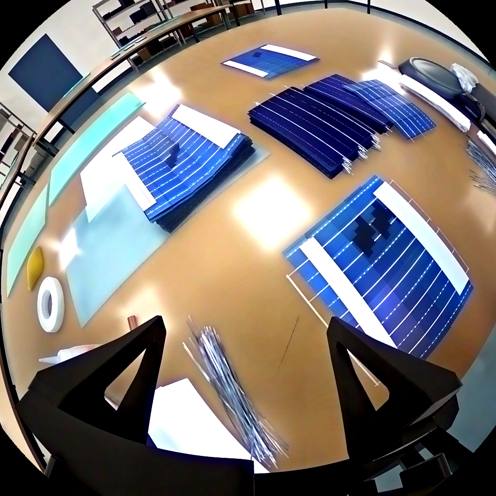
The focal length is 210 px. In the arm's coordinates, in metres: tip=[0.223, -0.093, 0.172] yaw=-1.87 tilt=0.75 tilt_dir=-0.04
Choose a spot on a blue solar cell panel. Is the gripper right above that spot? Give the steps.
Blue solar cell panel: pixel (344, 232)
Going straight down, the gripper lands at: (271, 319)
Offset right in the image: about 0.088 m
Offset up in the image: about 0.094 m
Image right, in the arm's axes = (cos(yaw), sin(yaw)) = (cos(-1.87), sin(-1.87)) = (-0.295, -0.956)
Image up, in the arm's axes = (-sin(yaw), cos(yaw)) = (0.956, -0.295)
Move = offset right * image right + offset up * image up = 0.088 * (-0.295, -0.956) + 0.094 * (0.956, -0.295) = (0.064, -0.112) m
New position = tip + move = (0.223, -0.093) + (0.064, -0.112) = (0.287, -0.205) m
Length of the move = sqrt(0.064^2 + (-0.112)^2) = 0.129 m
Lined up (within 0.02 m)? 0.129 >= 0.02, so no
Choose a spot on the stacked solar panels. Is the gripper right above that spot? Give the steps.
Stacked solar panels: pixel (184, 167)
Going straight down, the gripper lands at: (271, 319)
Offset right in the image: about -0.120 m
Offset up in the image: about 0.209 m
Image right, in the arm's axes = (cos(yaw), sin(yaw)) = (cos(-1.87), sin(-1.87)) = (-0.295, -0.956)
Image up, in the arm's axes = (-sin(yaw), cos(yaw)) = (0.956, -0.295)
Move = offset right * image right + offset up * image up = -0.120 * (-0.295, -0.956) + 0.209 * (0.956, -0.295) = (0.235, 0.053) m
New position = tip + move = (0.223, -0.093) + (0.235, 0.053) = (0.458, -0.040) m
Length of the move = sqrt(0.235^2 + 0.053^2) = 0.241 m
Lined up (within 0.02 m)? 0.241 >= 0.02, so no
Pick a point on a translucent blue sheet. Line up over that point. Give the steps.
Translucent blue sheet: pixel (111, 237)
Going straight down, the gripper lands at: (271, 319)
Offset right in the image: about -0.266 m
Offset up in the image: about 0.119 m
Image right, in the arm's axes = (cos(yaw), sin(yaw)) = (cos(-1.87), sin(-1.87)) = (-0.295, -0.956)
Image up, in the arm's axes = (-sin(yaw), cos(yaw)) = (0.956, -0.295)
Move = offset right * image right + offset up * image up = -0.266 * (-0.295, -0.956) + 0.119 * (0.956, -0.295) = (0.192, 0.219) m
New position = tip + move = (0.223, -0.093) + (0.192, 0.219) = (0.415, 0.126) m
Length of the move = sqrt(0.192^2 + 0.219^2) = 0.291 m
Lined up before the move (within 0.02 m)? 0.291 >= 0.02, so no
